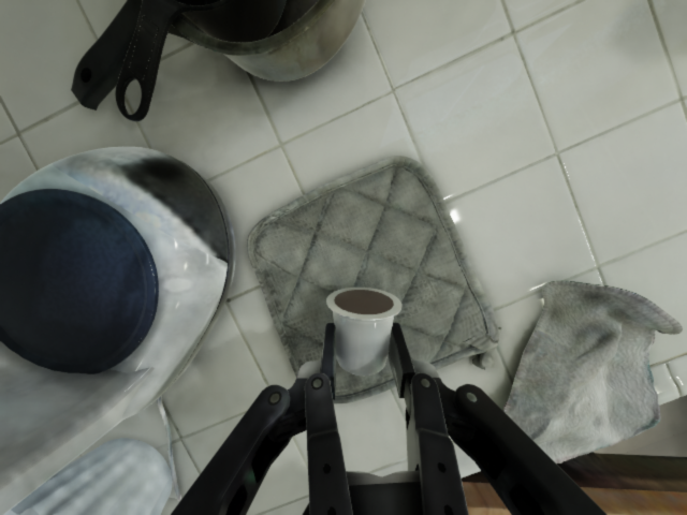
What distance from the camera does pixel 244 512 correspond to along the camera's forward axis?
0.073m

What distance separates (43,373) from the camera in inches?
5.61

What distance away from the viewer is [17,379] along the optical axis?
0.445ft

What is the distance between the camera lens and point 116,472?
0.178m

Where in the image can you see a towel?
(554, 393)

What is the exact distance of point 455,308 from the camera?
18.3cm

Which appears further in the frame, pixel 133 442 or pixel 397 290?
pixel 133 442

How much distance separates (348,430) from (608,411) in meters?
0.247

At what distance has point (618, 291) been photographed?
0.146 m

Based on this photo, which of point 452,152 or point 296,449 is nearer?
point 452,152

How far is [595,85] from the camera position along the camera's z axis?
174 mm

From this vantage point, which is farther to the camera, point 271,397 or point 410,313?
point 410,313

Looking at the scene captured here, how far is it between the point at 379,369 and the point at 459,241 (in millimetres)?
128

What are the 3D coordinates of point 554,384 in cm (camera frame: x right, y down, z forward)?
(17.7, 10.7, 16.7)

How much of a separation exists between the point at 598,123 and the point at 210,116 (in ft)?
1.138

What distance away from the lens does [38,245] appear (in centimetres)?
14.1

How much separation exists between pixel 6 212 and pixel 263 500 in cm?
33.3

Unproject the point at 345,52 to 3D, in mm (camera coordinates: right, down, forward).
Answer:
(1, -181, 176)
